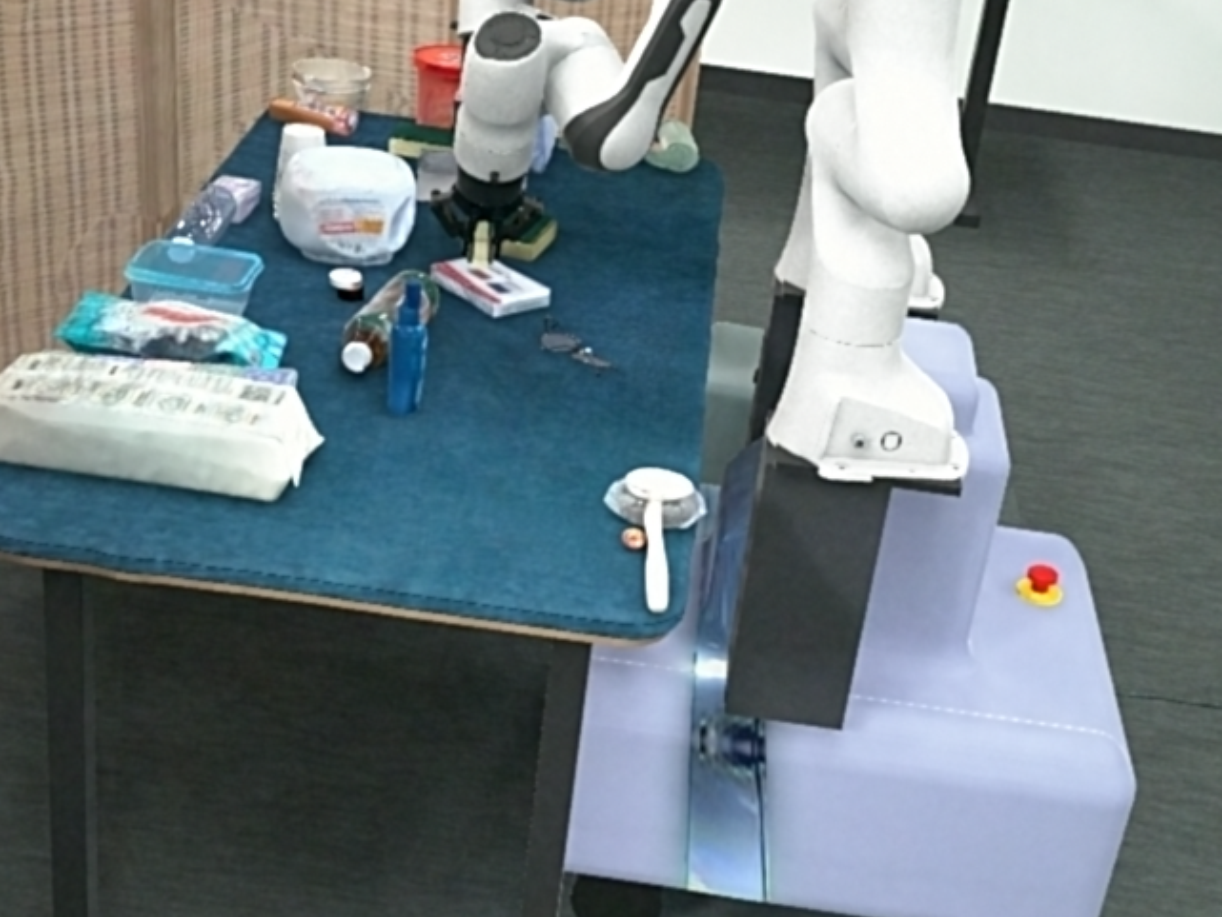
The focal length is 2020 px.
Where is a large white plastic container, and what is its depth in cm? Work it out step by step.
Location: (340, 206)
Edge pixels: (278, 206), (415, 206)
Size in pixels = 415 - 278 = 137 px
Physical size ≈ 17.0 cm
Distance = focal length * physical size / size in pixels = 2020 * 17.0 / 137 = 250.7 cm
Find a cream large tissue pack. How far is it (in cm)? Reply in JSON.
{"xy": [195, 447], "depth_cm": 198.2}
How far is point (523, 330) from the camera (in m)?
2.449
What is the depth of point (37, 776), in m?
2.817
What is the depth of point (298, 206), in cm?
250.6
